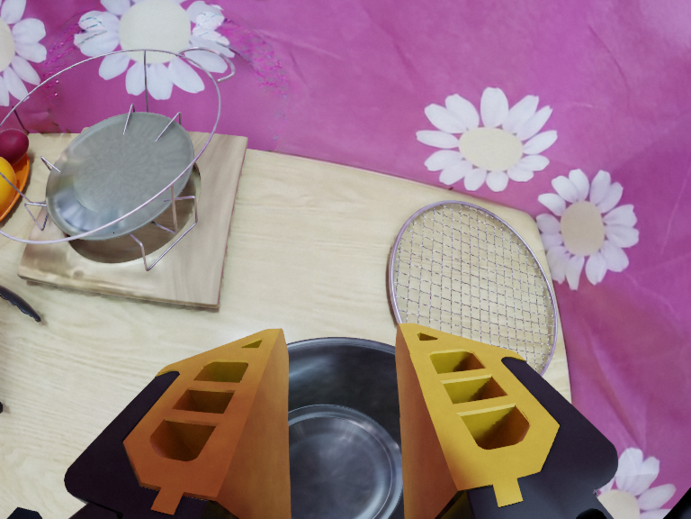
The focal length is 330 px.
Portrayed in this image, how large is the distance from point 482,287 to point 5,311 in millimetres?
562

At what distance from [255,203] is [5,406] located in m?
0.36

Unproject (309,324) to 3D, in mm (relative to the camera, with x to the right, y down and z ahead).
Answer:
(-34, 63, 308)

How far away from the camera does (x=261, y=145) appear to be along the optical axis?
15.82 inches

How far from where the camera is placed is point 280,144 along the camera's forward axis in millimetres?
402

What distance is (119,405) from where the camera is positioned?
221mm

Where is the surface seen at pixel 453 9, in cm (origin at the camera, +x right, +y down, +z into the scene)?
(9.1, -21.0, 20.9)

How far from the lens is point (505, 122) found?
29.9cm

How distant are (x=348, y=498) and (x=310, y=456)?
54 millimetres

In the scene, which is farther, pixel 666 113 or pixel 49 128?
pixel 49 128

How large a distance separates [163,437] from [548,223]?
55.6 cm

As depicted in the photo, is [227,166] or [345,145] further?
[345,145]

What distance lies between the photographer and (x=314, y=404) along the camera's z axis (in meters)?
0.26

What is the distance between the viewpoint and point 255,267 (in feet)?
1.04

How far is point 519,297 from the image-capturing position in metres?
0.40

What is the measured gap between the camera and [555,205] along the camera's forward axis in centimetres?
43.7

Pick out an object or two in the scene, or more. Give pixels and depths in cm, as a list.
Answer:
- wooden base board (194, 286): 26.7 cm
- wire stand (103, 227): 15.9 cm
- round wire grill (392, 257): 35.1 cm

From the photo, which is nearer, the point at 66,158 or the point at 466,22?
the point at 466,22
